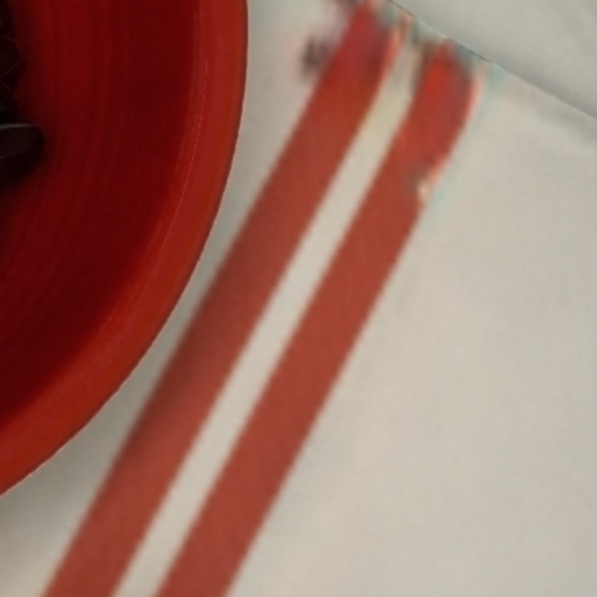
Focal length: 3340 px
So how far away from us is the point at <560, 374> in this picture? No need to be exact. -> approximately 51cm
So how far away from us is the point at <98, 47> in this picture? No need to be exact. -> approximately 47cm
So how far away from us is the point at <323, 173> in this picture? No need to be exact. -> approximately 51cm
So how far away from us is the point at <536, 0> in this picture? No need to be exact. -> approximately 54cm
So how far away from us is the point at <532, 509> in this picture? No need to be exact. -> approximately 50cm
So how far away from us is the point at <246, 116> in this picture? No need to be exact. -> approximately 51cm
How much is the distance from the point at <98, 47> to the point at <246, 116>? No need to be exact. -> approximately 5cm
